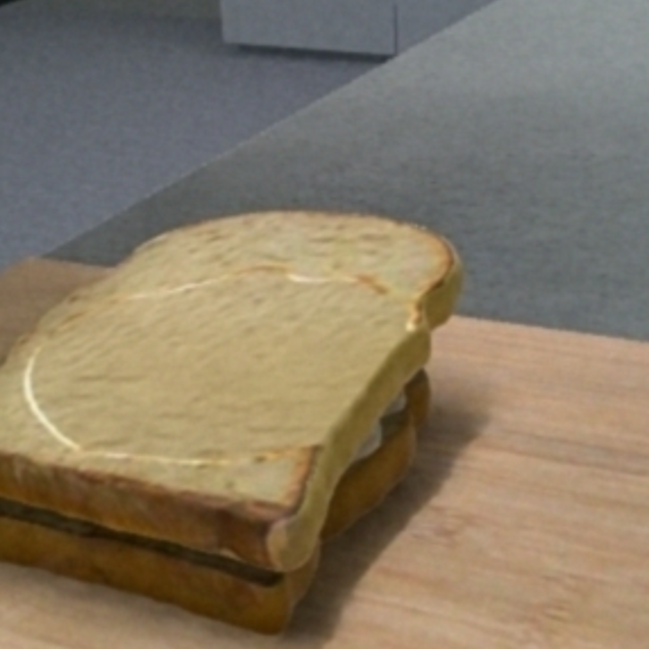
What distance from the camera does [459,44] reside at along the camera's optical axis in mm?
958

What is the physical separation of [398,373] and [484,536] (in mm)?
51

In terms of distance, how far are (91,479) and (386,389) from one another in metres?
0.09

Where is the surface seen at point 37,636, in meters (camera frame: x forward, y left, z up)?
(0.344, 0.072, -0.078)

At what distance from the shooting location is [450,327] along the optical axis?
49.7 centimetres

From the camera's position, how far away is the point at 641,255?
0.59 metres

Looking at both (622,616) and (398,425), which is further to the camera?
(398,425)

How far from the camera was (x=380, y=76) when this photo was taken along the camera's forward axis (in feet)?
2.92

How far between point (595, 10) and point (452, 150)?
0.35 metres

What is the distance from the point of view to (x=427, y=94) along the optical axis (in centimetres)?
84.5

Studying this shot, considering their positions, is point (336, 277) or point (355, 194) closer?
point (336, 277)

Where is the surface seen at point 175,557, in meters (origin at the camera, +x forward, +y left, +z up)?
(0.345, 0.037, -0.059)

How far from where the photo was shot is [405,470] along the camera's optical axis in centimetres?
40.1

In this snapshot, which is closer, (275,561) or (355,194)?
(275,561)

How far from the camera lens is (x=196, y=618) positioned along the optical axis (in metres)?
0.35

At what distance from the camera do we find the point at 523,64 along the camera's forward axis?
2.947ft
